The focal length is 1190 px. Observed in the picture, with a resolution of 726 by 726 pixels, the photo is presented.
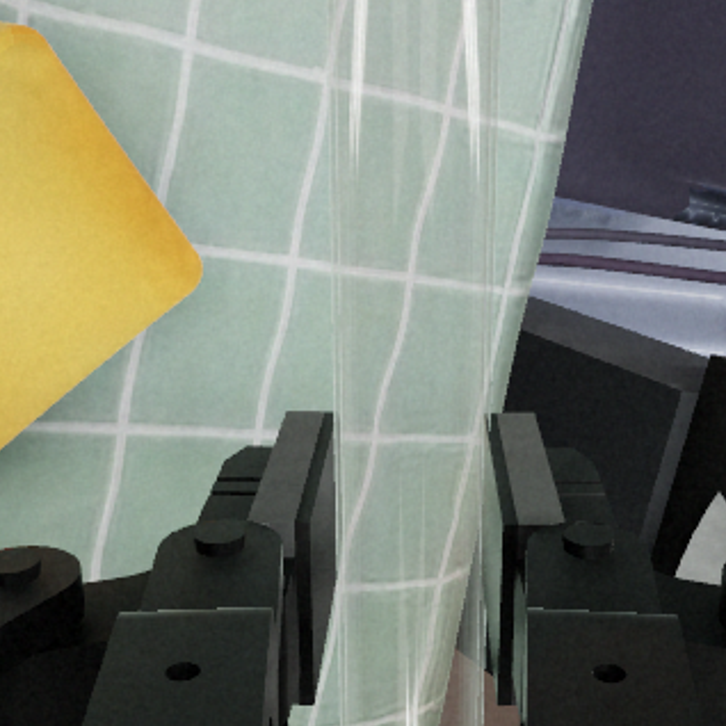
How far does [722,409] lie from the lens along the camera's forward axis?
1.379 feet

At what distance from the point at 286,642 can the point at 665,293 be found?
33.54 inches

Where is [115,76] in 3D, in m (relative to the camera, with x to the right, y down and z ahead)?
(-0.056, -0.065, 0.277)

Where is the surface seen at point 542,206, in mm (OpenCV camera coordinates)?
(55, -48, 360)

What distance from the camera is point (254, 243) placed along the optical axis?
30.9 cm

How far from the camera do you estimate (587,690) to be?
0.083 m

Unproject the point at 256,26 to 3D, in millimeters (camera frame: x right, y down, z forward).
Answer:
(-26, -82, 294)

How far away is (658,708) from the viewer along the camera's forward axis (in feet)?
0.265

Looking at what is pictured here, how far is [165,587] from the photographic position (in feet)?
0.358

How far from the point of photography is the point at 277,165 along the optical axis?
0.306 meters

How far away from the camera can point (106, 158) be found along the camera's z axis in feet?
0.824

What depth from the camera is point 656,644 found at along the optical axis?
0.089m

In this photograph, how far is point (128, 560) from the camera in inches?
12.42

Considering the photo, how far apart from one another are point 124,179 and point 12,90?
0.094ft
